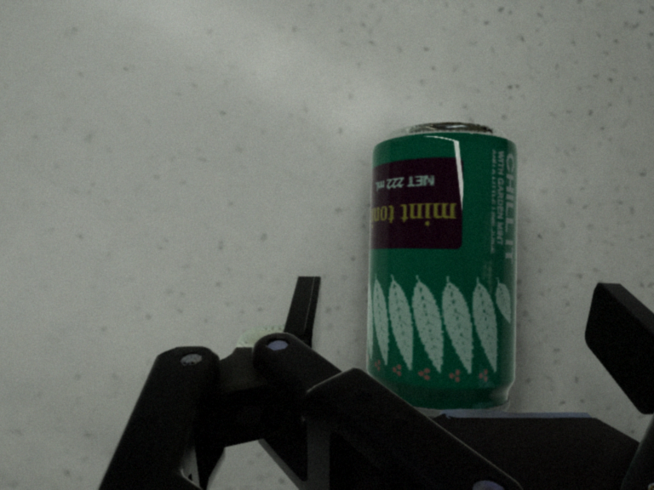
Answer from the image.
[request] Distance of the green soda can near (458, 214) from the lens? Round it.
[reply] 17 cm.
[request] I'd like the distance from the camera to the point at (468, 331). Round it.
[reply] 17 cm.
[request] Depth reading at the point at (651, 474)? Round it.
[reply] 7 cm.
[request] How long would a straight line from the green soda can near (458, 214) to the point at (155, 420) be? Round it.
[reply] 12 cm.
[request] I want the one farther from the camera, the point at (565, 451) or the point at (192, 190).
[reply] The point at (192, 190).
